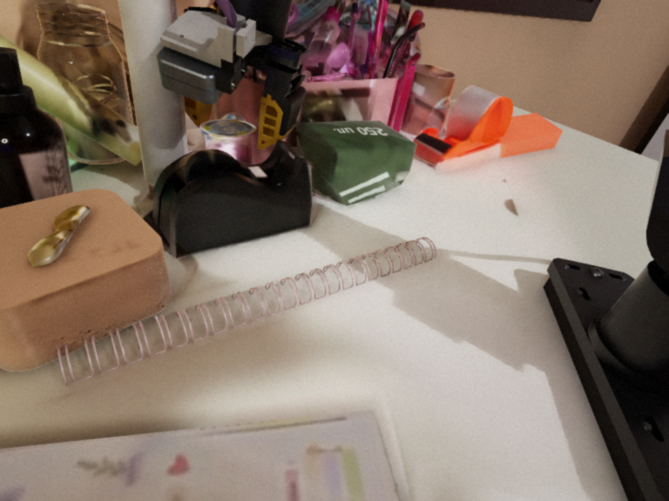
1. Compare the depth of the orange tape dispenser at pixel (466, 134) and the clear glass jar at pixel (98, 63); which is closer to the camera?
The clear glass jar.
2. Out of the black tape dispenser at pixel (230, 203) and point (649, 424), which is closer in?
Looks like point (649, 424).
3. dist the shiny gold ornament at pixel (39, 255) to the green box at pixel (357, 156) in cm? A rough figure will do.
About 27 cm.
